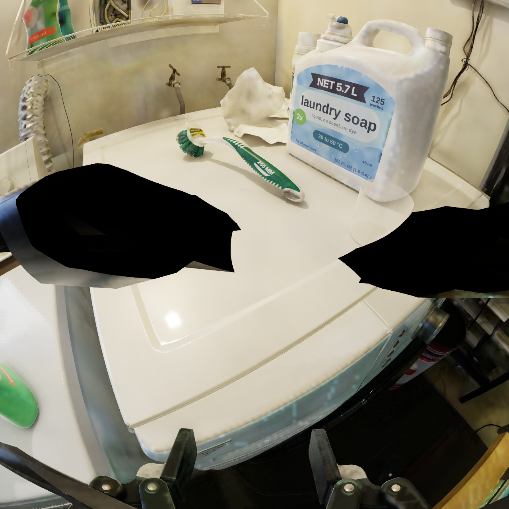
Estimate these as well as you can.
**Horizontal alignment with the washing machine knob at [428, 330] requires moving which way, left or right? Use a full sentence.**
Relative to the end effector, the washing machine knob at [428, 330] falls on the right.

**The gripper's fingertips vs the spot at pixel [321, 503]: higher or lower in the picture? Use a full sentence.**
The gripper's fingertips are higher in the picture.

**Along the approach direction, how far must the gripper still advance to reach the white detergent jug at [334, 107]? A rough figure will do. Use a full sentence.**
Along the gripper's pointing direction, the white detergent jug at [334, 107] lies ahead of the fingertips by 21 centimetres.

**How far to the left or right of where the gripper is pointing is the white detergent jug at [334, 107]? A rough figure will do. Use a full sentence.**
With respect to the gripper tips, the lateral displacement of the white detergent jug at [334, 107] is 11 centimetres to the right.

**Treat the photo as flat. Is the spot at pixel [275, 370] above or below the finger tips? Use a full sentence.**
The spot at pixel [275, 370] appears above the finger tips in the photo.

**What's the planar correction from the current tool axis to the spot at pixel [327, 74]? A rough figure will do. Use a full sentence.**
The planar move that aligns the end effector with the spot at pixel [327, 74] is 10 centimetres to the right and 33 centimetres up.

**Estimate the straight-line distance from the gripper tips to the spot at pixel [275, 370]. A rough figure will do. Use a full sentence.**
The spot at pixel [275, 370] sits 6 centimetres from the gripper's fingertips.

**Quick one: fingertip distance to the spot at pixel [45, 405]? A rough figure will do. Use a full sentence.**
The distance separating the spot at pixel [45, 405] from the fingertips is 27 centimetres.

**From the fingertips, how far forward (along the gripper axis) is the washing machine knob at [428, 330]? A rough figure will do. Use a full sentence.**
The along-axis distance from the fingertips to the washing machine knob at [428, 330] works out to 15 centimetres.

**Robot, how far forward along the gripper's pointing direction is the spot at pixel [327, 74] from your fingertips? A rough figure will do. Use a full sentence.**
Counting only the direction the gripper points, the spot at pixel [327, 74] is ahead of the jaw tips by 19 centimetres.

